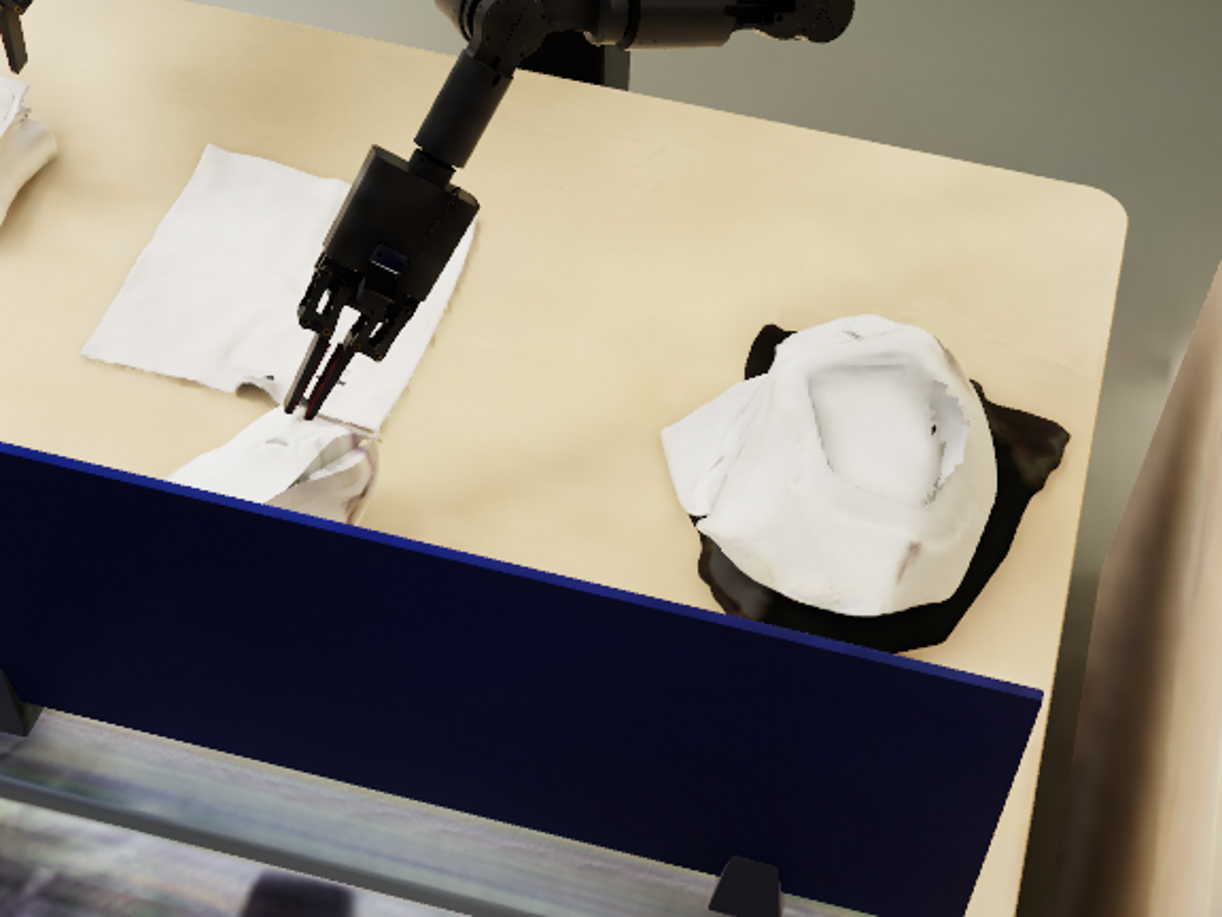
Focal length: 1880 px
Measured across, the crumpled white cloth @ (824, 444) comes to 0.22 meters.
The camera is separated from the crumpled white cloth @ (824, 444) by 1.66 meters.
